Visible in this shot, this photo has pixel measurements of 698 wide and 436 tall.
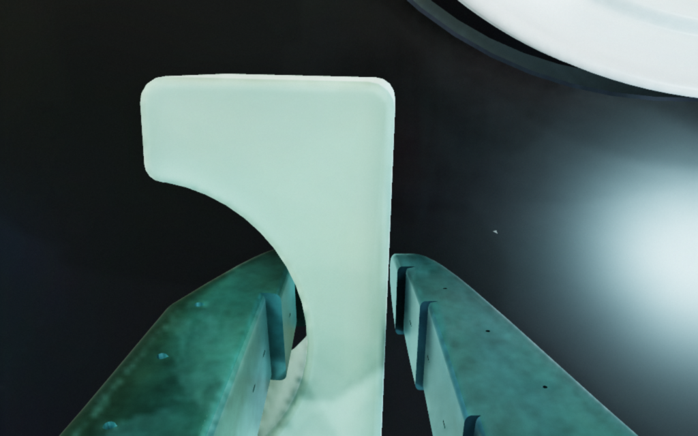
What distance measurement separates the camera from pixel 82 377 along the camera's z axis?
7.53 inches

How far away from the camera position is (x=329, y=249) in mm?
68

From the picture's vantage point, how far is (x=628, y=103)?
0.14 meters

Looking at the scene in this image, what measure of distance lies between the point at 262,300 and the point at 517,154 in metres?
0.09

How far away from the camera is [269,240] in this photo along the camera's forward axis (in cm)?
6.8

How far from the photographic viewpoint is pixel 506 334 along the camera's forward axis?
0.06 metres

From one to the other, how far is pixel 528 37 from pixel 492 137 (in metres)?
0.04

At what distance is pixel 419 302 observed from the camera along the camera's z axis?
72 mm

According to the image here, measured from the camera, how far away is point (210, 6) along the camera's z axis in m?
0.14

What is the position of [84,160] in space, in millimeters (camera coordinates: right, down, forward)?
(-73, -16, 160)

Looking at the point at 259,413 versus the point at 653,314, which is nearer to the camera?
the point at 259,413

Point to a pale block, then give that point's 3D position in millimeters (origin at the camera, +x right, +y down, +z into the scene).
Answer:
(277, 138), at (-8, -9, 65)

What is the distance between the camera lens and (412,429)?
0.592ft

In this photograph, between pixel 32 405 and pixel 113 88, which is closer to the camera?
pixel 113 88

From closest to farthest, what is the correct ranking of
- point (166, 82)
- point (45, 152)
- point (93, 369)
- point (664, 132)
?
point (166, 82)
point (664, 132)
point (45, 152)
point (93, 369)

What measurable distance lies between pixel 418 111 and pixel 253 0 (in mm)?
47

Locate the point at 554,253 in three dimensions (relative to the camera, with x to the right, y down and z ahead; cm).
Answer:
(5.4, 0.9, 15.2)
